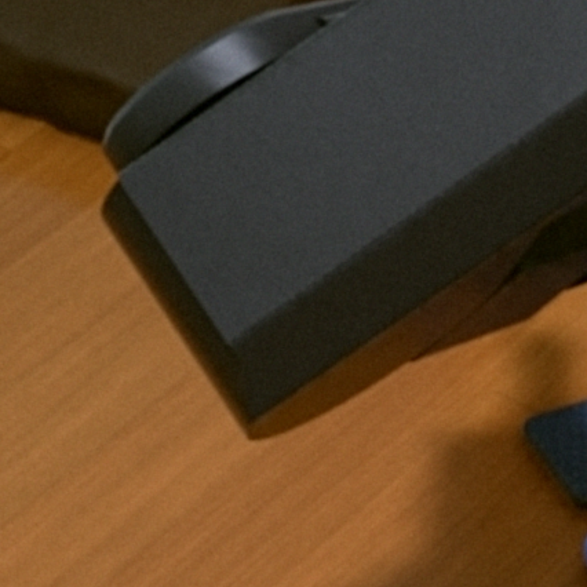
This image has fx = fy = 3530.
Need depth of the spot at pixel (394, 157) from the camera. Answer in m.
Approx. 1.07 m

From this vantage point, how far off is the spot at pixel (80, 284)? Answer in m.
Approx. 1.89 m

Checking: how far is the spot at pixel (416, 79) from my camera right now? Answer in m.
Approx. 1.07 m

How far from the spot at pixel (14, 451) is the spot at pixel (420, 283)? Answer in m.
Approx. 0.73 m

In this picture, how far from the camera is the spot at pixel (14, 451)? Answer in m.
Approx. 1.79 m

